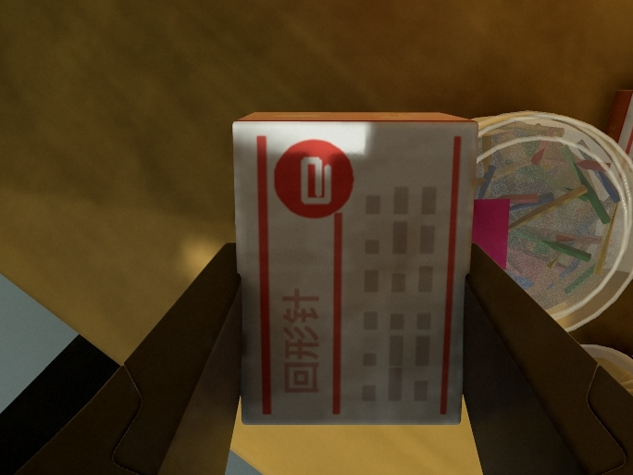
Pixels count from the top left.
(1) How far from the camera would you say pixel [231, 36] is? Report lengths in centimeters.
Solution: Looks like 17.4 centimeters.
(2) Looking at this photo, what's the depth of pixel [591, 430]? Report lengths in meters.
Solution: Estimated at 0.070 meters.
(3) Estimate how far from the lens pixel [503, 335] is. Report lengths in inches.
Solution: Pixel [503, 335] sits about 3.4 inches away.
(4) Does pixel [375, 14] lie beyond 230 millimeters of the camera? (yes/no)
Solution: no
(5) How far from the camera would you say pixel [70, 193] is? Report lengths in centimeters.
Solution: It's 18.5 centimeters away.
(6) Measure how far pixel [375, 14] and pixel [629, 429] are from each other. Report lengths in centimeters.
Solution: Best guess: 13.4 centimeters.
